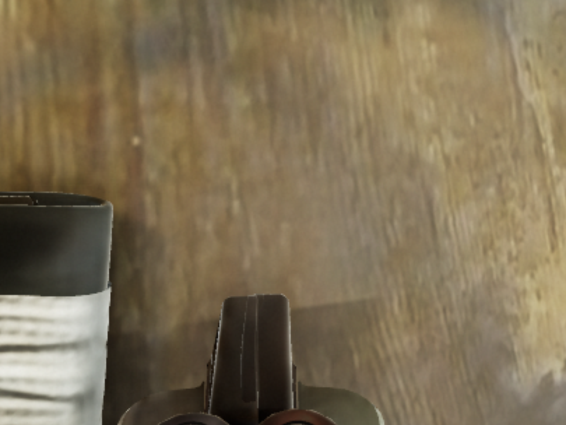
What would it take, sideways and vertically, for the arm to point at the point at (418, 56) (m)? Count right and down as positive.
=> [0.042, -0.047]
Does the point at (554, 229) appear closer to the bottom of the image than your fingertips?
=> no
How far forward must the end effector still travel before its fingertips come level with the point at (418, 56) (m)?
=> 0.067
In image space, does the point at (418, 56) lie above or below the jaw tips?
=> above
